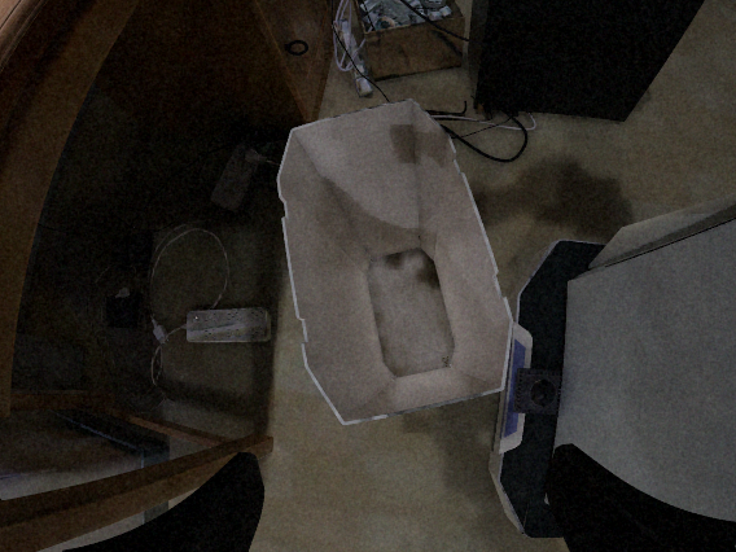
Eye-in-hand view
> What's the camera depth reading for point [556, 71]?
~27.4 inches
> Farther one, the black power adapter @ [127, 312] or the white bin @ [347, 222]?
the black power adapter
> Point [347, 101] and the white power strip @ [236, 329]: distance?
~24.7 inches
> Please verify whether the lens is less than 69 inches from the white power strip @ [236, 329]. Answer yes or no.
yes
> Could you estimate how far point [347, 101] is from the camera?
~37.0 inches
